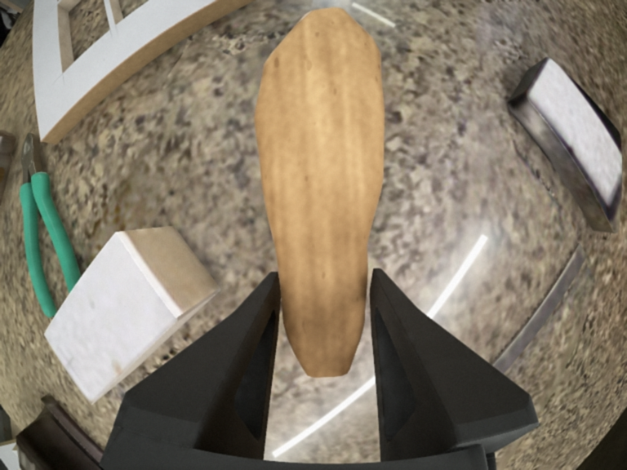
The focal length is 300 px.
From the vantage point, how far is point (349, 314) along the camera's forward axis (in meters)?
0.101

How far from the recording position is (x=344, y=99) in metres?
0.096

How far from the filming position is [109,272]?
11.3 cm

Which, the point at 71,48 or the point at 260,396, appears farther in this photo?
the point at 71,48

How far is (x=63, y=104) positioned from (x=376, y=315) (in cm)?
24.4

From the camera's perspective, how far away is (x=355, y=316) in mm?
102

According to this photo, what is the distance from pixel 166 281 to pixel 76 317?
6.2cm

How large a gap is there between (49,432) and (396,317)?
1.174 feet

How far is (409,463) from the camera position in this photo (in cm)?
3.6

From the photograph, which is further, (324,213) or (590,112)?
(590,112)

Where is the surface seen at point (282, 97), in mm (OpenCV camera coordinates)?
(-11, -49, 97)

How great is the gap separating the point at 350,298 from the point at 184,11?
0.632 ft

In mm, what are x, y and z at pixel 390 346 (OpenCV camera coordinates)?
(27, 39, 96)

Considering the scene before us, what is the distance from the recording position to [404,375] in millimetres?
90

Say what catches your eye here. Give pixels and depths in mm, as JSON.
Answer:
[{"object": "long grey metal strip", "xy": [531, 331], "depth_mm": 157}, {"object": "brown wooden block", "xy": [344, 175], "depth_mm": 97}, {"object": "green handled pliers", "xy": [30, 196], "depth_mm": 161}]

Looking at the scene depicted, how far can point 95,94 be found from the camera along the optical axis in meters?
0.152

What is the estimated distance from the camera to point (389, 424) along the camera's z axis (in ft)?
0.266
